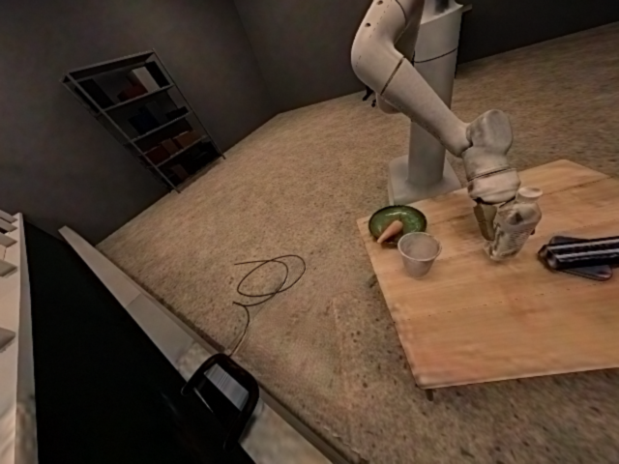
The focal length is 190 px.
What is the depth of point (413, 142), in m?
0.933
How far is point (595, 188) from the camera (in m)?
0.595
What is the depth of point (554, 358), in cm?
38.3
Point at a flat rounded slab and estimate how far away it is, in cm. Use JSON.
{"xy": [598, 274], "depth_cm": 43.7}
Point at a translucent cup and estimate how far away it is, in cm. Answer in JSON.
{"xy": [424, 252], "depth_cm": 57.8}
